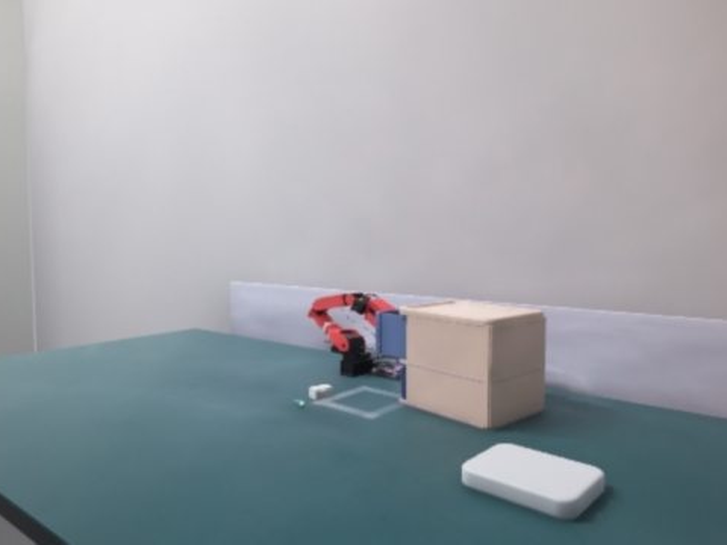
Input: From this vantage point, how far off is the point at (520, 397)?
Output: 77.3 centimetres
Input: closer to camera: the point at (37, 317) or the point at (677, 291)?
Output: The point at (677, 291)
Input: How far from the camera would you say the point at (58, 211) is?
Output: 208.1 centimetres
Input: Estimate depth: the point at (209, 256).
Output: 152.2 centimetres
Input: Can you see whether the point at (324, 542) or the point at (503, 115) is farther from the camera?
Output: The point at (503, 115)
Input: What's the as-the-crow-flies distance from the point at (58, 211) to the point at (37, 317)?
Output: 47.4 centimetres
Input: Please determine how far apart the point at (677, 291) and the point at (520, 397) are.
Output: 29.2 centimetres
